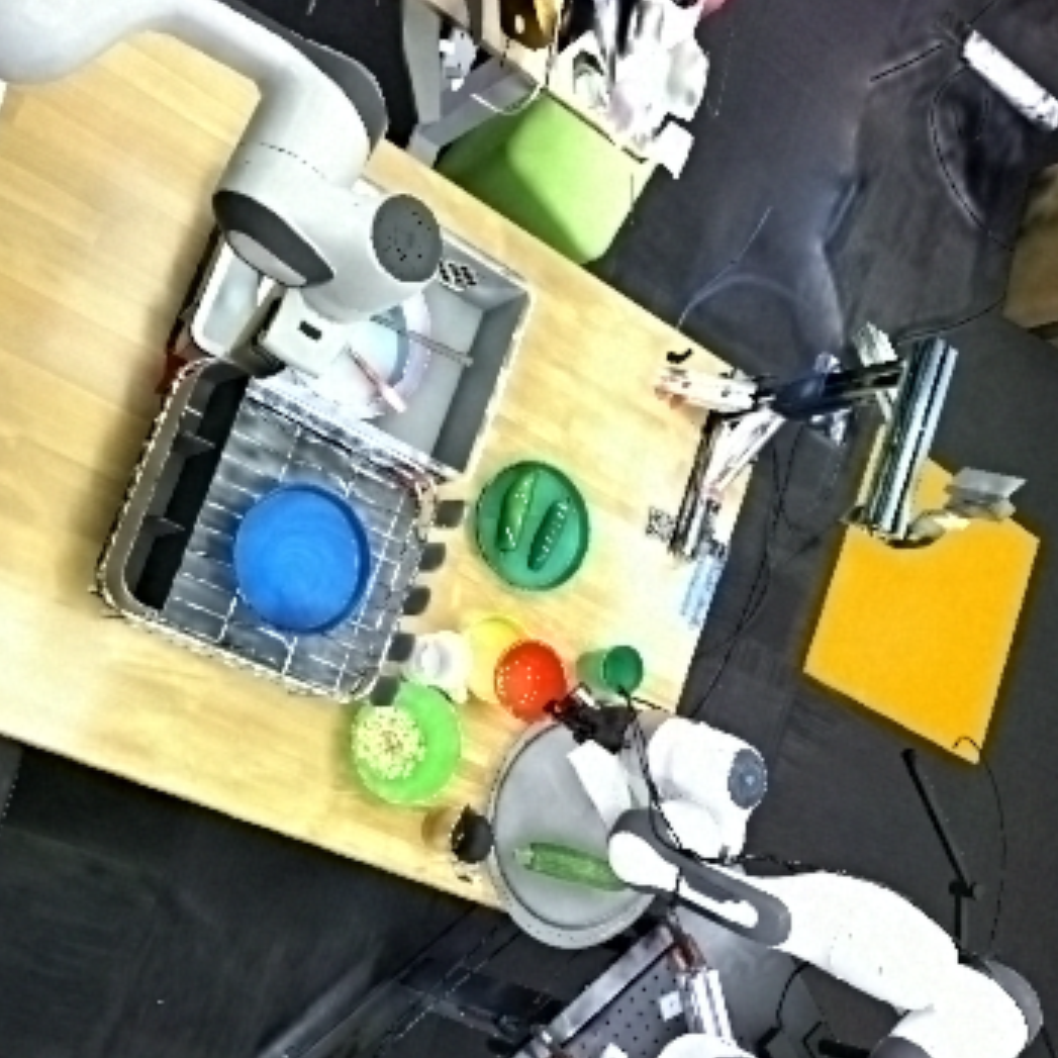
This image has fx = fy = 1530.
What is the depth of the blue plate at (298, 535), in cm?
190.0
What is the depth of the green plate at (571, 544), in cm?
216.1
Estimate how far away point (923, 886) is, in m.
3.67
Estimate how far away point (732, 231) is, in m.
3.34
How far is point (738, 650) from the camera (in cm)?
335.2
